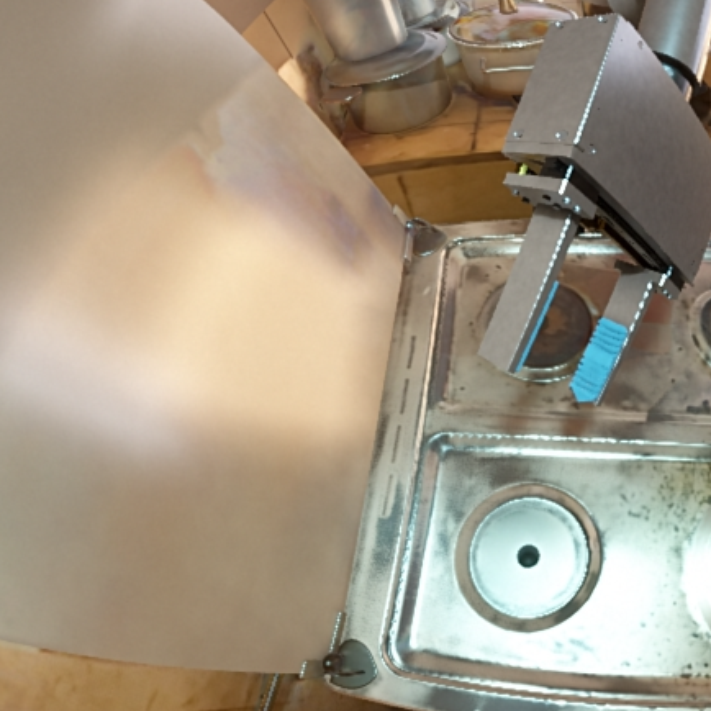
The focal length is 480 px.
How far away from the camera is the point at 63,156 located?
247 mm

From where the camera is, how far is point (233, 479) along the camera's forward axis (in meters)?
0.319

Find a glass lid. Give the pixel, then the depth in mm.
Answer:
(523, 25), 543 mm

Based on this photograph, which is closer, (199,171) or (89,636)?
(89,636)

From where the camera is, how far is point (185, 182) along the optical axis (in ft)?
1.062

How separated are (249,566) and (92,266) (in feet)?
0.749

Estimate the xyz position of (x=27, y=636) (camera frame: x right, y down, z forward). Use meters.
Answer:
(-0.176, 0.141, 0.183)

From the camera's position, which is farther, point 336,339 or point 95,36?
point 336,339

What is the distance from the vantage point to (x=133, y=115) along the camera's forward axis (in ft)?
0.955

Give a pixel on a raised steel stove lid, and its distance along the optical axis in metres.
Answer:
(107, 226), 0.270 metres

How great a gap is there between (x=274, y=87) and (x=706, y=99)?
0.606 meters

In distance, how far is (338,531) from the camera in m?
0.396

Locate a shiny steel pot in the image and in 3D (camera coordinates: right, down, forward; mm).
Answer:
(367, 10), at (19, -476, 552)

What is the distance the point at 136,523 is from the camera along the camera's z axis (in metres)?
0.255

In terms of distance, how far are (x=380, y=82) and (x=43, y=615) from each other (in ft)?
2.288

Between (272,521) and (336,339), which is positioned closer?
(272,521)

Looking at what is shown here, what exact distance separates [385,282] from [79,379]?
35.1 centimetres

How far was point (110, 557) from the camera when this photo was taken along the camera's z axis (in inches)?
9.28

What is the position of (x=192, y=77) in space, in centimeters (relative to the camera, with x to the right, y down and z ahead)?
(-12.7, -23.0, 33.7)

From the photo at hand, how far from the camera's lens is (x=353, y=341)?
45.9 centimetres
